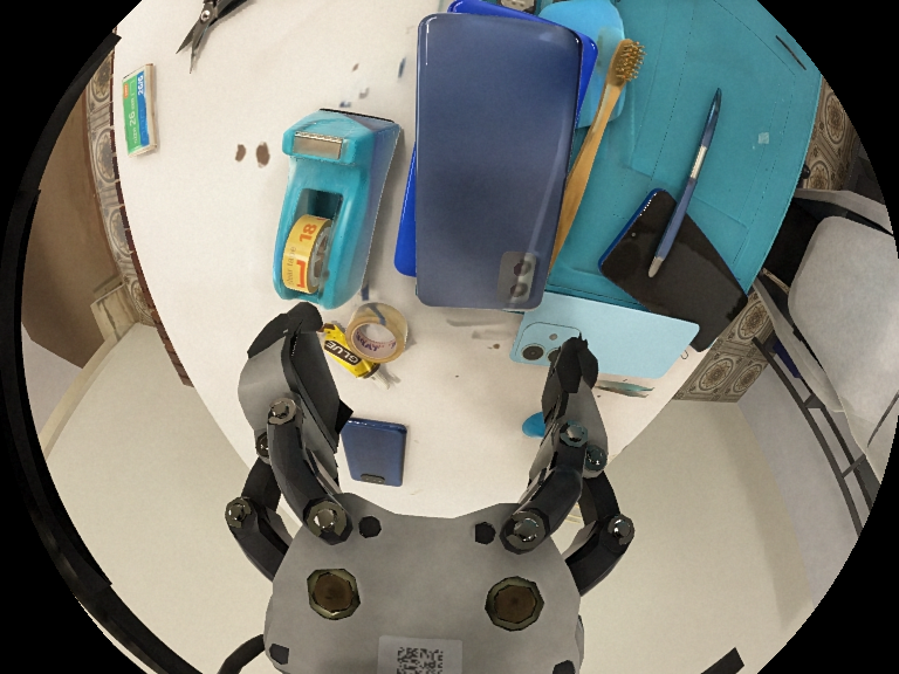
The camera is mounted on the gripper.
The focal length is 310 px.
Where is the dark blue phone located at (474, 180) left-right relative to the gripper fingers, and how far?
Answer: right by 1.4 centimetres
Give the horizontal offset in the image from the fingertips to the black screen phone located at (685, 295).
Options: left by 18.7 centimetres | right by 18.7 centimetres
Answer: right by 18.7 centimetres
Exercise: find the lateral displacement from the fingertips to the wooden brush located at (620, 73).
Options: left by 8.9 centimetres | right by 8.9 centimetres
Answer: right by 8.9 centimetres
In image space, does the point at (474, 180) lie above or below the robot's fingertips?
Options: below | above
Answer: above
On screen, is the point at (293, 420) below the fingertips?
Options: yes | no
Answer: yes
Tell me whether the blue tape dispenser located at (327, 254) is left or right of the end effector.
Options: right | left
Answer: left
